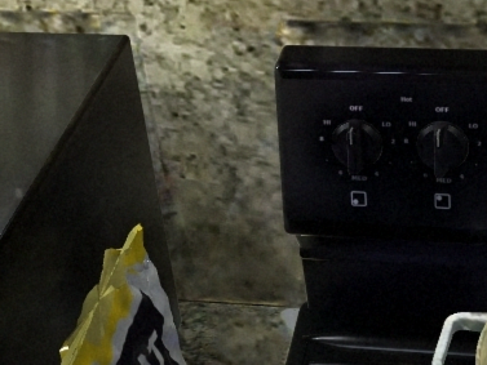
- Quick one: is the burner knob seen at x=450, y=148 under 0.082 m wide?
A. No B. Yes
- B
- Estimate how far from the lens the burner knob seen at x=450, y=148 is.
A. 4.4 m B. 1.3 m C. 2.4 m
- B
